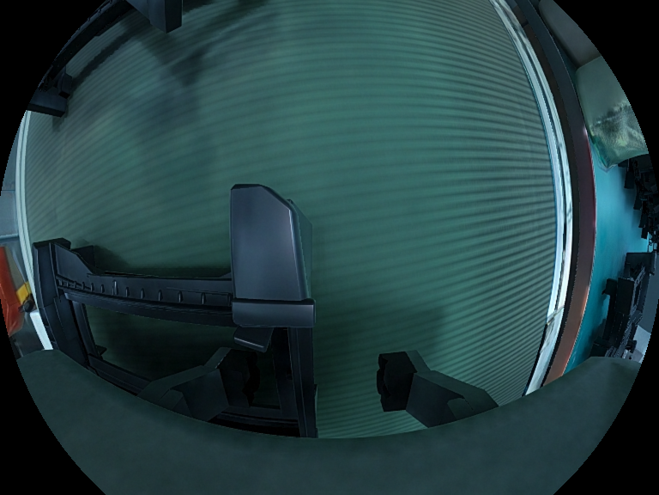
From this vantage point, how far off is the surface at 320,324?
12.0cm
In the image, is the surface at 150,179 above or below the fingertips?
above
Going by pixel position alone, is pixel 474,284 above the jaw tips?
yes
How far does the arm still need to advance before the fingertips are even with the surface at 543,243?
5.1cm
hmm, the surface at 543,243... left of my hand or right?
right
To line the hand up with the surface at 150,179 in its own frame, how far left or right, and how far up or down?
left 9.5cm, up 8.4cm
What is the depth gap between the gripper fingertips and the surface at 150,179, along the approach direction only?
2.2cm
